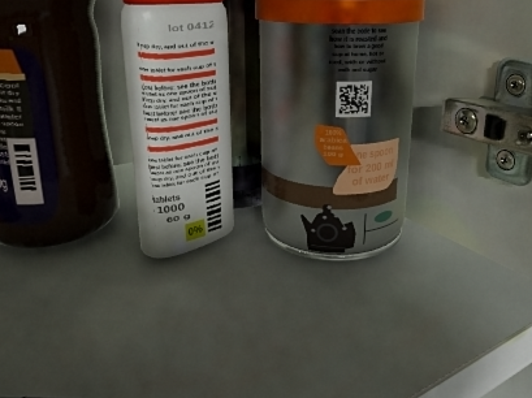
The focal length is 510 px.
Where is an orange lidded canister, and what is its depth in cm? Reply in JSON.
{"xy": [334, 107], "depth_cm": 21.2}
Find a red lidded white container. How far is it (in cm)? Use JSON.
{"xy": [174, 96], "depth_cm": 21.6}
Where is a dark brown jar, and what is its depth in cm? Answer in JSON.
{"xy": [29, 194], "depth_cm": 23.3}
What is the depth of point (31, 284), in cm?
21.5
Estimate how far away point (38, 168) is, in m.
0.231
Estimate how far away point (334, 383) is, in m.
0.162
